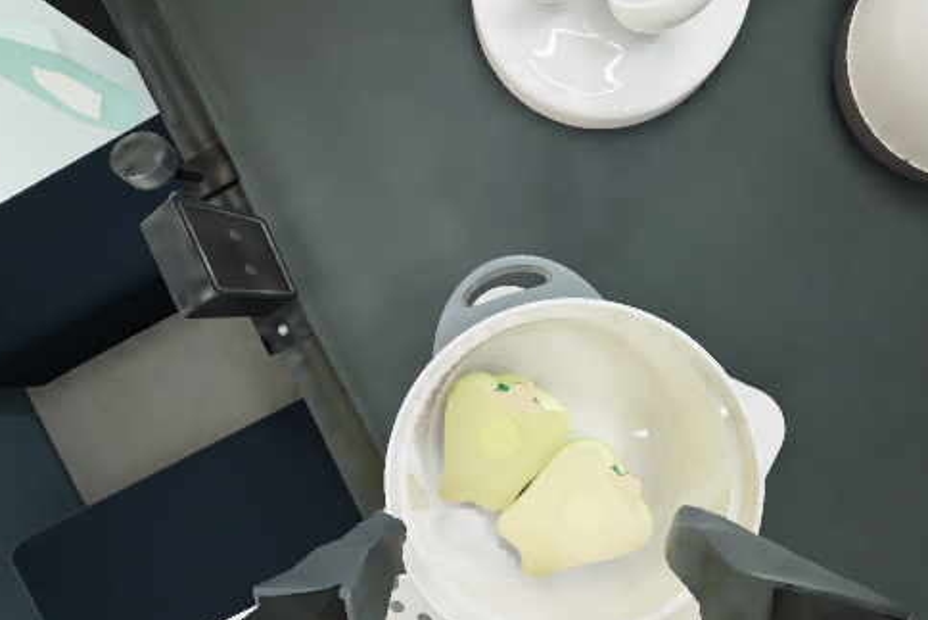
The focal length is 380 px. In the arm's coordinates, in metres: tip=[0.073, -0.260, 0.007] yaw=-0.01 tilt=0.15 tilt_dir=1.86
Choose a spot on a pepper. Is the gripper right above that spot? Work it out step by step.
Pepper: at (510, 417)
Where the gripper would land: (522, 457)
Offset right in the image ~ -0.005 m
Offset up in the image ~ 0.017 m
Image right, in the arm's axes = (cos(yaw), sin(yaw)) = (cos(-0.01), sin(-0.01)) = (1.000, -0.010)
Image up, in the arm's axes = (-sin(yaw), cos(yaw)) = (0.010, 1.000)
Move = offset right * image right + offset up * image up = -0.005 * (1.000, -0.010) + 0.017 * (0.010, 1.000) = (-0.005, 0.017) m
New position = tip + move = (0.073, -0.260) + (-0.005, 0.017) = (0.068, -0.243) m
Length of the move = sqrt((-0.005)**2 + 0.017**2) = 0.018 m
Lined up (within 0.02 m)? 0.018 < 0.02, so yes
